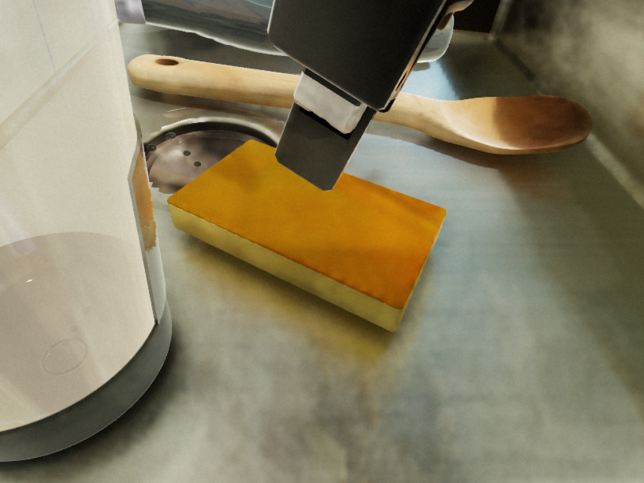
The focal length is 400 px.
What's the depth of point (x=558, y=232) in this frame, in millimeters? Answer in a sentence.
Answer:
In camera coordinates, point (x=558, y=232) has a depth of 220 mm.
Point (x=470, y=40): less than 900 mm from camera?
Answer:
yes
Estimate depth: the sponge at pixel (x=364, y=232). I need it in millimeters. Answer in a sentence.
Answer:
The camera sees the sponge at pixel (x=364, y=232) at a depth of 177 mm.
